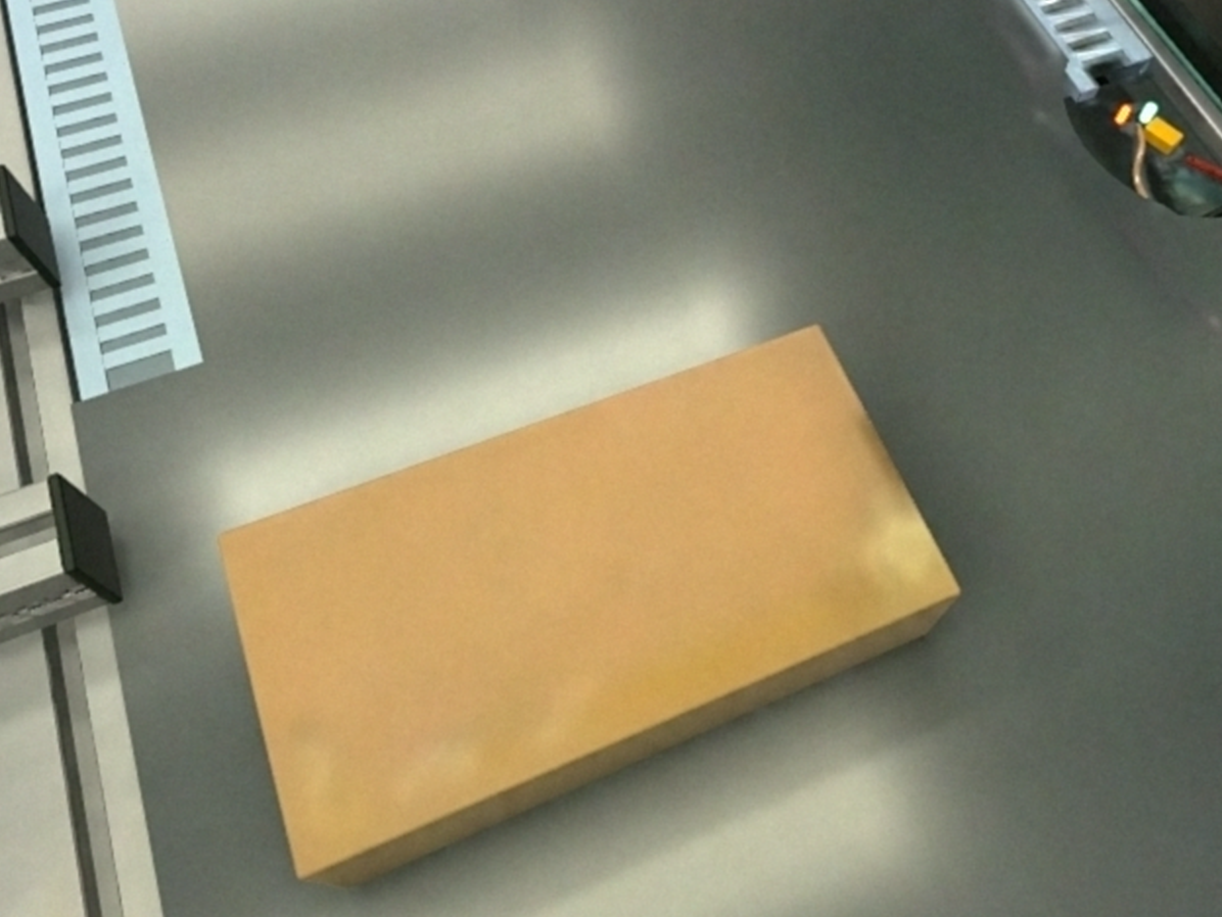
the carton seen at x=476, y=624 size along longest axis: 17.6 cm
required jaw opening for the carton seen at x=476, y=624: 9.4 cm
